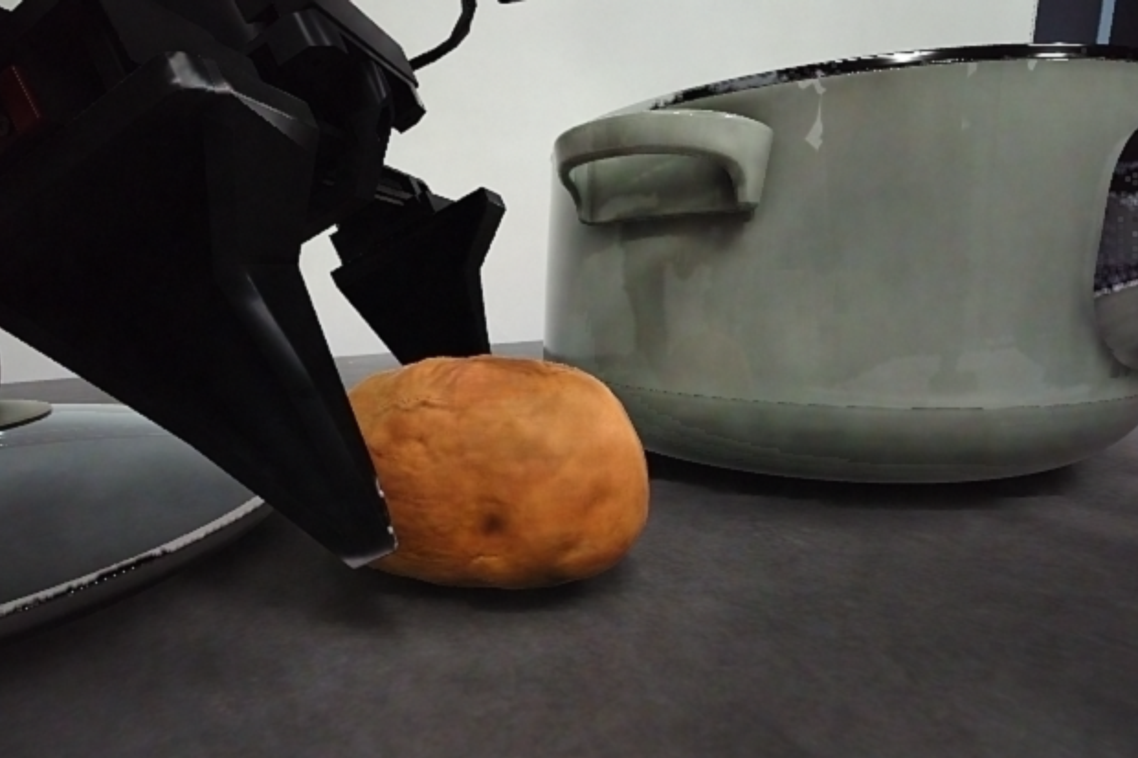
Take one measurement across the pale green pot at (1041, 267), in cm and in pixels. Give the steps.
Physical size ≈ 12.6 cm
Edges: (876, 55), (876, 482)
Size in the image = 482 − 55 = 427 px
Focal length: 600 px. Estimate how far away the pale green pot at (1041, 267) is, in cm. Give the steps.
Depth = focal length × physical size ÷ size in the image = 600 × 12.6 ÷ 427 = 17.7 cm
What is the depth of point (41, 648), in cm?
13.3
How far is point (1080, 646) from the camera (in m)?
0.124
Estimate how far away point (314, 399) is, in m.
0.102
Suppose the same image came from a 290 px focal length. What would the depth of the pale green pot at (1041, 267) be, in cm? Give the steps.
Depth = focal length × physical size ÷ size in the image = 290 × 12.6 ÷ 427 = 8.6 cm
